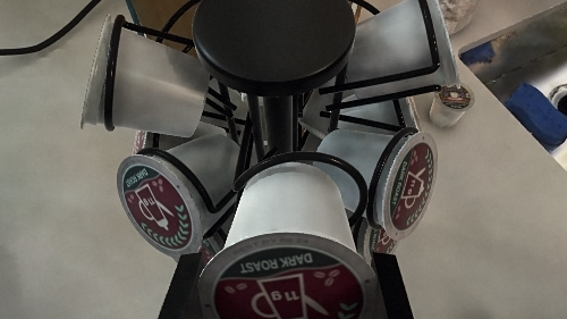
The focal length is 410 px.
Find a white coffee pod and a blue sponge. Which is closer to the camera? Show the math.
White coffee pod: at (285, 299), depth: about 11.0 cm
Blue sponge: at (540, 116), depth: about 73.5 cm
Comparison: 11.0 < 73.5
Closer: white coffee pod
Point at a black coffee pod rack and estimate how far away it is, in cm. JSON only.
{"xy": [296, 48], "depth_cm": 15.5}
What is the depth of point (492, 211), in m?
0.49
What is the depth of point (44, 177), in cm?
50.3
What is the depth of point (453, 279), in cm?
44.8
